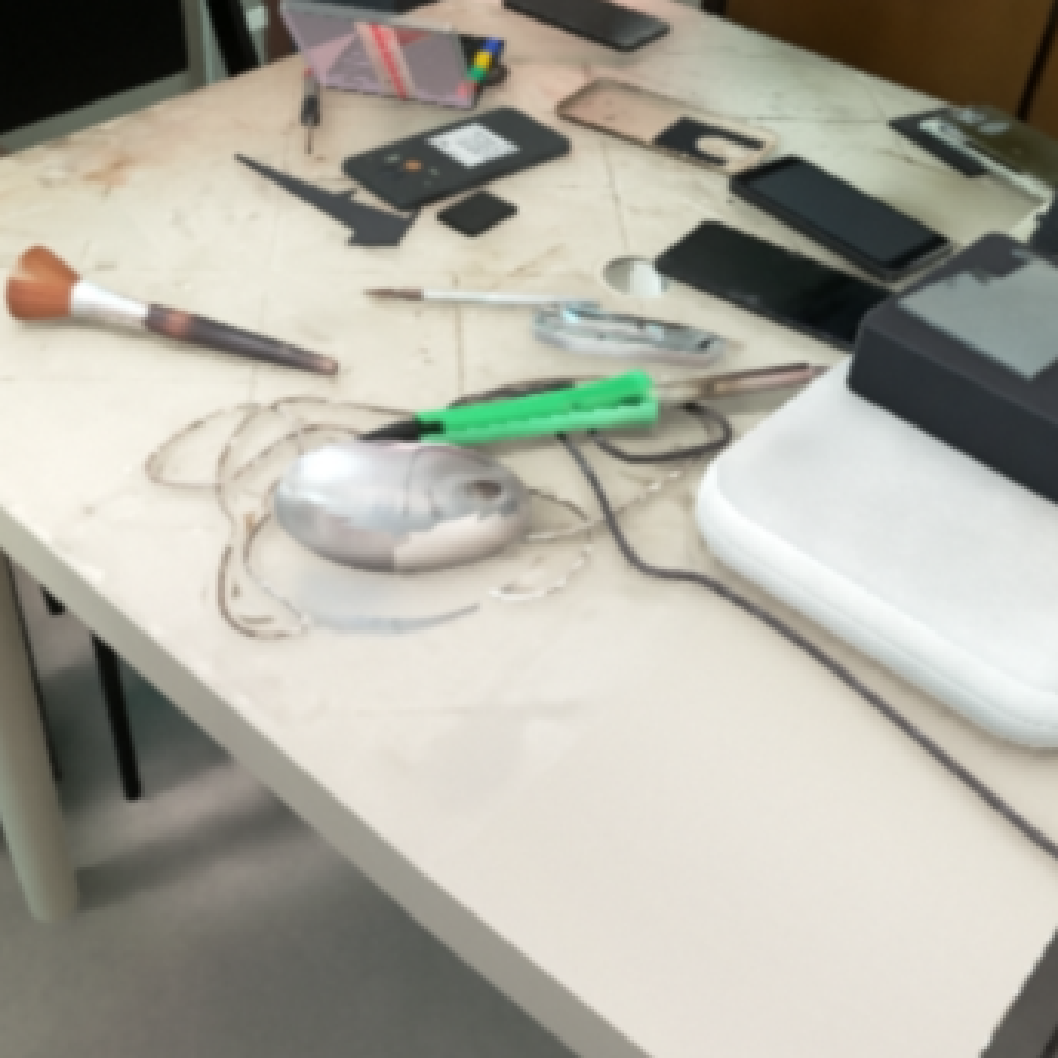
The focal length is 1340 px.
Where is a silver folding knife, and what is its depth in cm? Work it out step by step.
Location: (665, 336)
Edge pixels: (529, 321), (723, 353)
Apparent size = √((723 - 529)² + (353 - 321)²) = 197 px
Real size ≈ 11.6 cm
Distance from the camera = focal length × real size / apparent size = 1340 × 11.6 / 197 = 78.9 cm
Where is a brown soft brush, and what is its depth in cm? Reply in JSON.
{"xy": [53, 293], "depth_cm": 76.0}
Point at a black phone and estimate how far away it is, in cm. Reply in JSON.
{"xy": [770, 281], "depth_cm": 85.2}
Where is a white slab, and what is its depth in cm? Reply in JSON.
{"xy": [951, 588], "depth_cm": 59.6}
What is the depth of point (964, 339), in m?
0.667
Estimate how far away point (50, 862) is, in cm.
118.2
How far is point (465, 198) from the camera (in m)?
0.913
